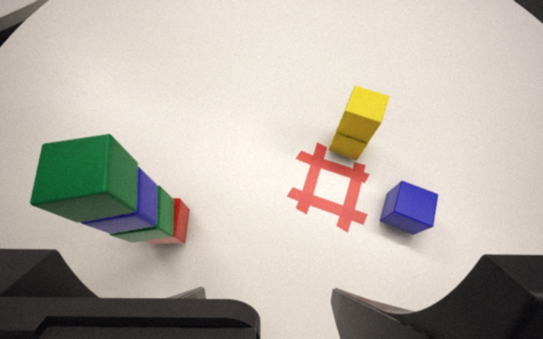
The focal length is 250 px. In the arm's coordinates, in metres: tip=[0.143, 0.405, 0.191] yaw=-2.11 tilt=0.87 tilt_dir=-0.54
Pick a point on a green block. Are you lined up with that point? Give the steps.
Green block: pixel (78, 163)
Where the gripper would land, going straight down: (267, 292)
Offset right in the picture ≈ -0.138 m
Offset up in the picture ≈ 0.081 m
Picture right, in the arm's axes = (cos(yaw), sin(yaw)) = (cos(-2.11), sin(-2.11)) = (-0.513, -0.858)
Picture up, in the arm's axes = (-sin(yaw), cos(yaw)) = (0.858, -0.513)
Move = offset right × picture right + offset up × picture up = -0.138 × (-0.513, -0.858) + 0.081 × (0.858, -0.513) = (0.140, 0.077) m
Goal = tip + move = (0.143, 0.405) + (0.140, 0.077) = (0.283, 0.482) m
Distance to move = √(0.140² + 0.077²) = 0.160 m
Lined up (within 0.02 m)? 0.160 ≥ 0.02, so no
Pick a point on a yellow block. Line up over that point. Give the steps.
Yellow block: pixel (367, 104)
Where the gripper would land, going straight down: (267, 292)
Offset right in the picture ≈ 0.129 m
Offset up in the picture ≈ 0.227 m
Picture right, in the arm's axes = (cos(yaw), sin(yaw)) = (cos(-2.11), sin(-2.11)) = (-0.513, -0.858)
Picture up, in the arm's axes = (-sin(yaw), cos(yaw)) = (0.858, -0.513)
Move = offset right × picture right + offset up × picture up = 0.129 × (-0.513, -0.858) + 0.227 × (0.858, -0.513) = (0.129, -0.227) m
Goal = tip + move = (0.143, 0.405) + (0.129, -0.227) = (0.272, 0.178) m
Distance to move = √(0.129² + (-0.227)²) = 0.261 m
Lined up to begin with (within 0.02 m)? 0.261 ≥ 0.02, so no
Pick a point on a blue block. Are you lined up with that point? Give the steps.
Blue block: pixel (415, 203)
Where the gripper would land, going straight down: (267, 292)
Offset right in the picture ≈ 0.191 m
Offset up in the picture ≈ 0.106 m
Picture right, in the arm's axes = (cos(yaw), sin(yaw)) = (cos(-2.11), sin(-2.11)) = (-0.513, -0.858)
Picture up, in the arm's axes = (-sin(yaw), cos(yaw)) = (0.858, -0.513)
Move = offset right × picture right + offset up × picture up = 0.191 × (-0.513, -0.858) + 0.106 × (0.858, -0.513) = (-0.007, -0.218) m
Goal = tip + move = (0.143, 0.405) + (-0.007, -0.218) = (0.136, 0.187) m
Distance to move = √((-0.007)² + (-0.218)²) = 0.218 m
Lined up (within 0.02 m)? 0.218 ≥ 0.02, so no
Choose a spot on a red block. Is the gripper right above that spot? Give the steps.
Red block: pixel (181, 236)
Where the gripper would land, going straight down: (267, 292)
Offset right in the picture ≈ -0.115 m
Offset up in the picture ≈ 0.065 m
Picture right, in the arm's axes = (cos(yaw), sin(yaw)) = (cos(-2.11), sin(-2.11)) = (-0.513, -0.858)
Picture up, in the arm's axes = (-sin(yaw), cos(yaw)) = (0.858, -0.513)
Move = offset right × picture right + offset up × picture up = -0.115 × (-0.513, -0.858) + 0.065 × (0.858, -0.513) = (0.115, 0.065) m
Goal = tip + move = (0.143, 0.405) + (0.115, 0.065) = (0.258, 0.470) m
Distance to move = √(0.115² + 0.065²) = 0.132 m
Lined up (within 0.02 m)? 0.132 ≥ 0.02, so no
